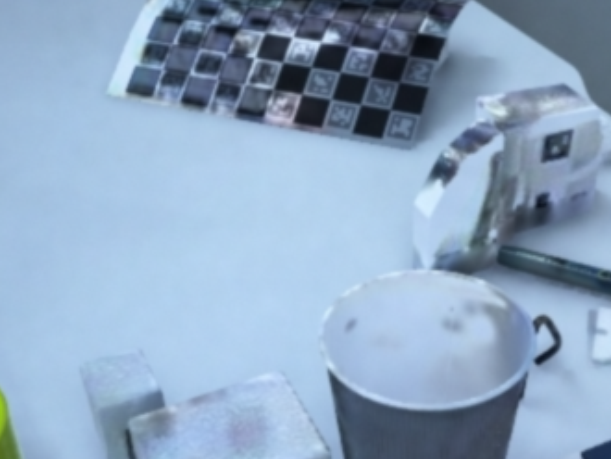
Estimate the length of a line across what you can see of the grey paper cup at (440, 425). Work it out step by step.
Real span ≈ 8.4 cm
Opposite edges: (333, 397), (509, 444)
Apparent span = √((509 − 333)² + (444 − 397)²) = 182 px
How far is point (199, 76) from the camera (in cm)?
90.2
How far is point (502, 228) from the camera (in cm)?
73.0
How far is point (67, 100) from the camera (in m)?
0.901
